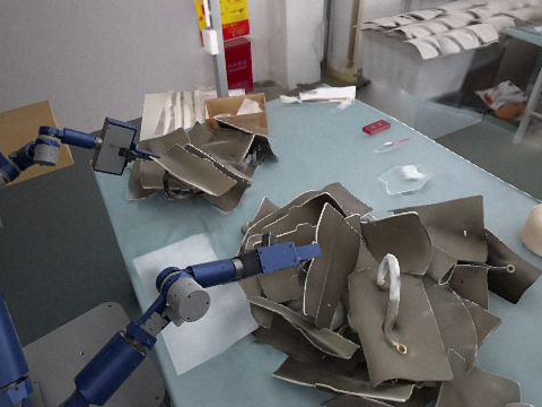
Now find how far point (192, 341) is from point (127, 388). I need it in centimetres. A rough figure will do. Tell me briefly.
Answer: I'd say 52 cm.
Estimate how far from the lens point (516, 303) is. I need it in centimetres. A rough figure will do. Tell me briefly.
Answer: Depth: 94 cm.
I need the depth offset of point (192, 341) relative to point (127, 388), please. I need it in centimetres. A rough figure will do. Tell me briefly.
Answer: Roughly -33 cm.
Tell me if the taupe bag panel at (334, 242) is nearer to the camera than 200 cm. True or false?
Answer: True
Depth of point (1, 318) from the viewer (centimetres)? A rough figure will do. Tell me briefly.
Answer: Its depth is about 47 cm.
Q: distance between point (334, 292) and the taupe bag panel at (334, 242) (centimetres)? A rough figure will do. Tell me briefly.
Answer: That's roughly 12 cm.
